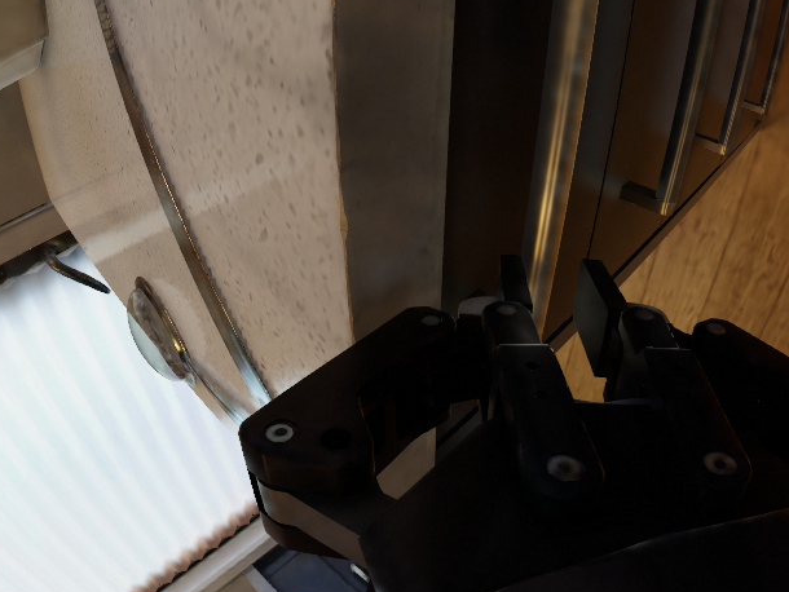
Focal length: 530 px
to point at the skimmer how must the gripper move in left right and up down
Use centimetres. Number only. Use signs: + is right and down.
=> (-20.0, +7.1)
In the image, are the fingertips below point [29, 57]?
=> yep
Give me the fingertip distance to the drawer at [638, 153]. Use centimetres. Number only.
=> 18.2
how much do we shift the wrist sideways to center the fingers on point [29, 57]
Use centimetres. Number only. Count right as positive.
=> -33.1
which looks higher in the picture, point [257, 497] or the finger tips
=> the finger tips
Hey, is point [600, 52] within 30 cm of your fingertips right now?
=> yep
